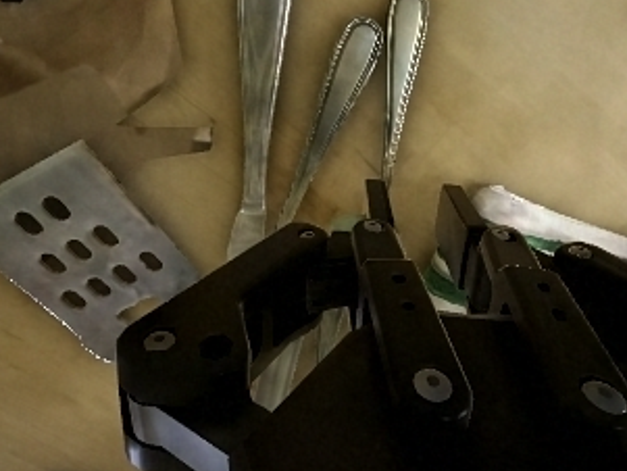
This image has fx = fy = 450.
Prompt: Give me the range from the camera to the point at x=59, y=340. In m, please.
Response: Estimated at 0.285 m.

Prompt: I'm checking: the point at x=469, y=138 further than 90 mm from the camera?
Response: yes

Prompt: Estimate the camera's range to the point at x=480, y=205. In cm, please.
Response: Roughly 21.3 cm.

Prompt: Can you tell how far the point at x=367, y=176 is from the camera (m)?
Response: Maybe 0.223 m.

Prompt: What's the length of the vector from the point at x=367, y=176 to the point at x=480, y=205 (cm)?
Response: About 5.6 cm.

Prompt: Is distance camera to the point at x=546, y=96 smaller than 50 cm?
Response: yes

